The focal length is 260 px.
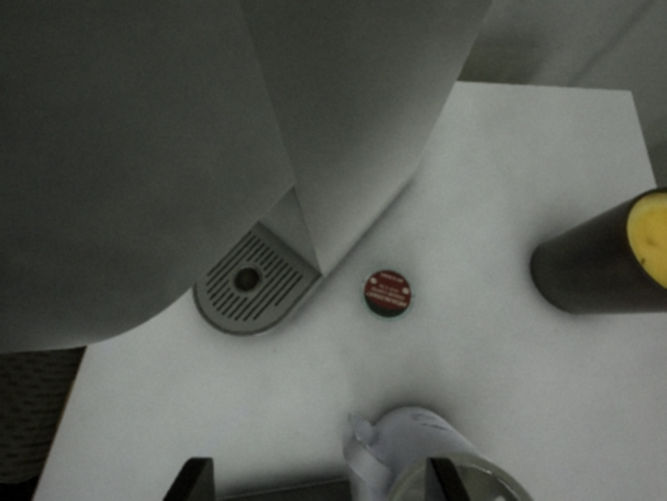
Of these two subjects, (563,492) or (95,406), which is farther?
(95,406)

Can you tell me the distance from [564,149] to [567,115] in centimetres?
5.2

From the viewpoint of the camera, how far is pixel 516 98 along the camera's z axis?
13.54 inches

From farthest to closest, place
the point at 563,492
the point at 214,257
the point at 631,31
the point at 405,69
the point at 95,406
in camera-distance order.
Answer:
the point at 631,31 > the point at 95,406 > the point at 563,492 > the point at 405,69 > the point at 214,257

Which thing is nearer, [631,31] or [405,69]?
[405,69]

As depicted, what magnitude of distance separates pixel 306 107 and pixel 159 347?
29.2cm

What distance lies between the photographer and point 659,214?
0.638 ft

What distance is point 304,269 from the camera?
10.15 inches

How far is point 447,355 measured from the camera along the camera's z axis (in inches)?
10.15

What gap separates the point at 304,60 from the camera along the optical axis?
0.205ft

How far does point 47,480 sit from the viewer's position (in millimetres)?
238

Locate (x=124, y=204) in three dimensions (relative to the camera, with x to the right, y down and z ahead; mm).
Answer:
(-40, -9, 50)

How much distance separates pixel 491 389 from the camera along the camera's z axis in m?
0.248

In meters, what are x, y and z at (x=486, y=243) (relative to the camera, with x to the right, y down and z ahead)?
(0.168, -0.008, 0.289)

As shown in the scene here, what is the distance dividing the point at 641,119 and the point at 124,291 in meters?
0.972

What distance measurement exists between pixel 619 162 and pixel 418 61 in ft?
1.188

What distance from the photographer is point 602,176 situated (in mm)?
308
